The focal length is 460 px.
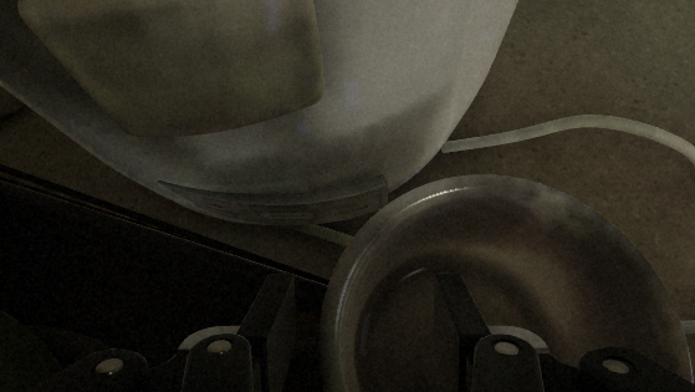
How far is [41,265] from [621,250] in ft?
0.847

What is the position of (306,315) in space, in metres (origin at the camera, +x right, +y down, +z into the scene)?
(-0.020, 0.057, 0.224)

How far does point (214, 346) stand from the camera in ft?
0.293

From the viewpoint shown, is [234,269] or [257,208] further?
[234,269]

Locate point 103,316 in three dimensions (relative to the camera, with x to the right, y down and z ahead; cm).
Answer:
(-11.7, 5.8, 22.8)

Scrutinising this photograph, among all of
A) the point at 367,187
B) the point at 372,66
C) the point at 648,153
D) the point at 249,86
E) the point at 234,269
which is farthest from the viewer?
the point at 648,153

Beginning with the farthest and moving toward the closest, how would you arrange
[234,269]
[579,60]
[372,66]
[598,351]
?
[579,60] → [234,269] → [372,66] → [598,351]

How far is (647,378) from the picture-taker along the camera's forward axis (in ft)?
0.252

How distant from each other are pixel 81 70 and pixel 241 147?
62 millimetres

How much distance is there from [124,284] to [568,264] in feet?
0.667

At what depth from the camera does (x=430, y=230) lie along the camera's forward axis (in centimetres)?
18.3

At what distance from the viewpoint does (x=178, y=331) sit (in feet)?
0.733

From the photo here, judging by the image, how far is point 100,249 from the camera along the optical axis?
24.0 cm

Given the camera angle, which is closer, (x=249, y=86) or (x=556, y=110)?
(x=249, y=86)

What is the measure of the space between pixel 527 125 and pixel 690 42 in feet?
0.453

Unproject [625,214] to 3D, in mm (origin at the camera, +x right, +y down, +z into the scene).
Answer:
(166, 11, 269)

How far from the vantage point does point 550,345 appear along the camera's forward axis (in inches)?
8.02

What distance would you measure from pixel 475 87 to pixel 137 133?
0.149 m

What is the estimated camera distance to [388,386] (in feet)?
0.673

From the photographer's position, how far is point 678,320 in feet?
0.432

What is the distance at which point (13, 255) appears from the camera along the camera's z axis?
0.788 ft

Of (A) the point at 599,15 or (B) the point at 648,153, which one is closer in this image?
(B) the point at 648,153

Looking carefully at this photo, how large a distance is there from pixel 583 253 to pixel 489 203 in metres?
0.036
